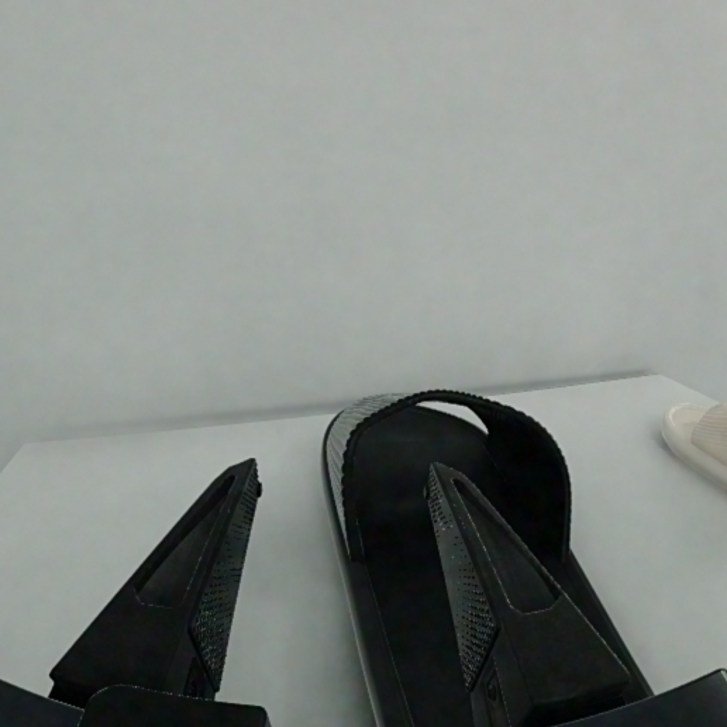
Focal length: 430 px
**Out of the spot at column 172, row 605 and the spot at column 416, row 303, which one is the farther away?**
The spot at column 416, row 303.

**Tell me how far it is between the spot at column 175, row 299 and the spot at column 317, row 359. Give it in meters.**
Approx. 0.103 m.

**What depth does the camera see the spot at column 613, row 45 at? Give it in meters.**
Approx. 0.279 m.

**For my depth test, please say which of the spot at column 317, row 359 and the spot at column 175, row 299 is the farther object.**
The spot at column 317, row 359.

